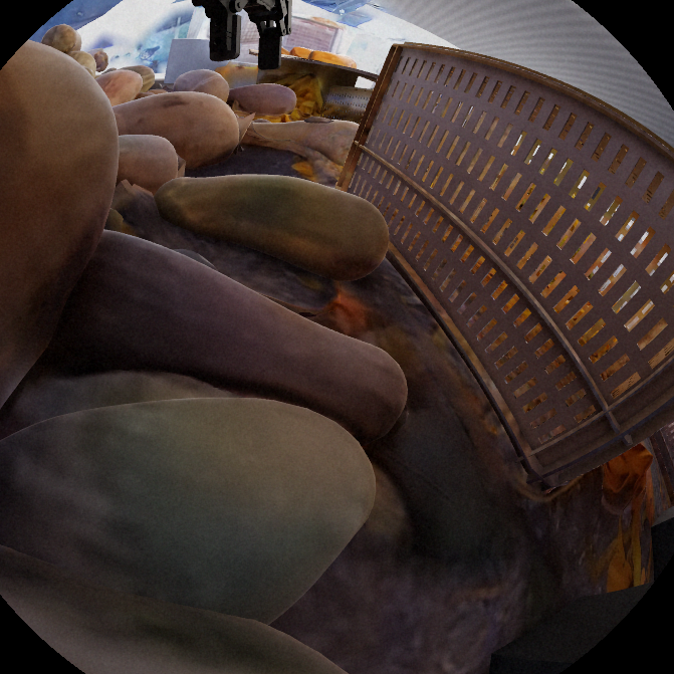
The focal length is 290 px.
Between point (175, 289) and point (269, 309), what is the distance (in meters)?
0.051

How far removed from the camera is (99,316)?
10.6 cm

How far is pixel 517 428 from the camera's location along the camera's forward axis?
209 millimetres

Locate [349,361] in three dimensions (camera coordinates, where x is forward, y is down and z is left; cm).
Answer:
(14.8, 1.2, -0.6)

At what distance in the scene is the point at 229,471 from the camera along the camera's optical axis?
0.069m

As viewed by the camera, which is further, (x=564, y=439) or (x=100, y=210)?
(x=564, y=439)

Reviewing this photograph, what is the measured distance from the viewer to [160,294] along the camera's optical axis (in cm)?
12.0

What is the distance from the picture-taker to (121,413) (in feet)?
0.235

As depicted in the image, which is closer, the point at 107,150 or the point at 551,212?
the point at 107,150

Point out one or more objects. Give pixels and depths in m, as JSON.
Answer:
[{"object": "loose squash", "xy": [227, 335], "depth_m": 0.132}, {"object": "tan squash", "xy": [338, 135], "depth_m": 0.446}]

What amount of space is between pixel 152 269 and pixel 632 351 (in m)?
0.301

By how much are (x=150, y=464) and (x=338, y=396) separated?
0.095 m

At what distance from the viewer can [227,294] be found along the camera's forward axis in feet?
0.460

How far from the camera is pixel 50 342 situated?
0.099 meters

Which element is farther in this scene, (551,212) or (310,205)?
(310,205)

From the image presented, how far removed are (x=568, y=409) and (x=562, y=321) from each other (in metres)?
0.069

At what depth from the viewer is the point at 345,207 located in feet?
0.776

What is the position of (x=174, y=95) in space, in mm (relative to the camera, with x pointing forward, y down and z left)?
(273, -368, 242)
